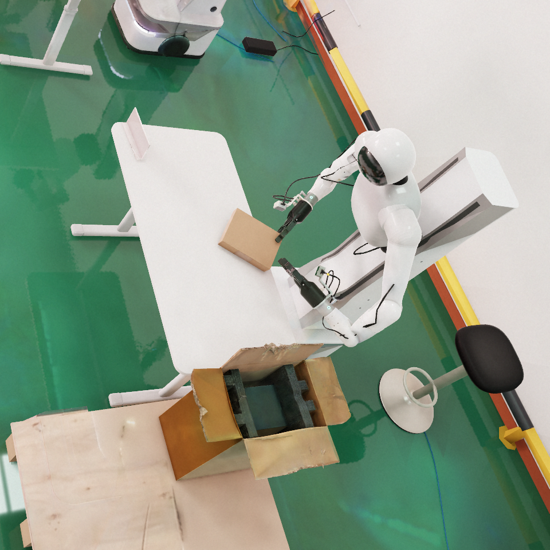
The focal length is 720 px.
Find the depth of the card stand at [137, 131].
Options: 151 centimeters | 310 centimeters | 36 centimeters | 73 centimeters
310 centimeters

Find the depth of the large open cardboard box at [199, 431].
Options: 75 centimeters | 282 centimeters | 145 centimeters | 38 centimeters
282 centimeters

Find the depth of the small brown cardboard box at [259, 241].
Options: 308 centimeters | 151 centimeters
308 centimeters

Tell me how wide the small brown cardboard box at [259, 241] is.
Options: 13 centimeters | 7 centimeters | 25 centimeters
25 centimeters

